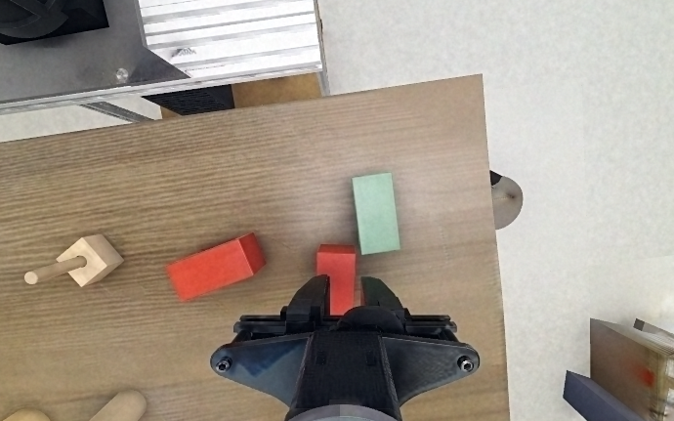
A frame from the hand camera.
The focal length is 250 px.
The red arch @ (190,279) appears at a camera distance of 19.4 centimetres.
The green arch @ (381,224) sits 18.6 centimetres from the camera.
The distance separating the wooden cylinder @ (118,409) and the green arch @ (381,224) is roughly 27.2 centimetres.
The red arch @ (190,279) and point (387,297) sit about 15.4 centimetres from each other.
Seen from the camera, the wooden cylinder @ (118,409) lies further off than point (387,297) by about 9.9 centimetres.
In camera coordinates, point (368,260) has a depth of 21.9 centimetres.
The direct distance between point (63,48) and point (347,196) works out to 26.0 centimetres.
